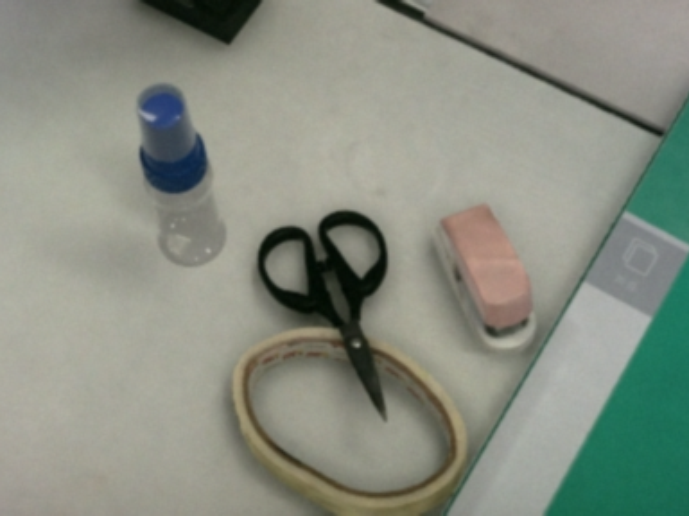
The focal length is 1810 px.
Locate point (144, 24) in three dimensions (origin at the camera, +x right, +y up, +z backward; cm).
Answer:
(-9.9, 11.6, -90.3)

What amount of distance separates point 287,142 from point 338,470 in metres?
0.169

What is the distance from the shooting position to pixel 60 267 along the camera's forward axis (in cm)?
84.1

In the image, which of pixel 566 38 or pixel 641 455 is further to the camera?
pixel 566 38

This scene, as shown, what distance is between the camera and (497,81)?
88.0 centimetres

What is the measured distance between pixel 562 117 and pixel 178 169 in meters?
0.206

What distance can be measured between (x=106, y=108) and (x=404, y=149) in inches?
5.76

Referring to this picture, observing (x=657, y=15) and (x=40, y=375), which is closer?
(x=40, y=375)

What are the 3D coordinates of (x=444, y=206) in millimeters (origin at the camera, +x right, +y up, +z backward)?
(47, 24, -849)

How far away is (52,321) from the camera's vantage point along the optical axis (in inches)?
32.61

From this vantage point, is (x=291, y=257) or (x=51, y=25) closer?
(x=291, y=257)

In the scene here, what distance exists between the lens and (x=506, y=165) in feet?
2.814

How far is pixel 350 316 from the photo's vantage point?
0.801 metres

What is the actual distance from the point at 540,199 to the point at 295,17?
158 mm

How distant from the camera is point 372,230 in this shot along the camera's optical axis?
2.732 feet

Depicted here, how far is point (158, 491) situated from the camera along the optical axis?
788 mm

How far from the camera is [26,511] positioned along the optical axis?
786 millimetres
